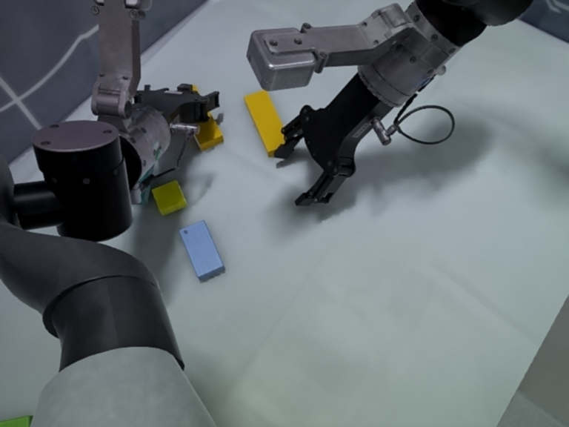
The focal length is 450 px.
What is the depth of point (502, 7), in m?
0.346
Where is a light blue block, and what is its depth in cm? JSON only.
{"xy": [190, 236], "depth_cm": 49.2}
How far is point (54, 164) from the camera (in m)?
0.303
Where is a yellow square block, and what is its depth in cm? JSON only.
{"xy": [166, 201], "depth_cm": 51.1}
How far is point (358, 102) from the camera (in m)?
0.428
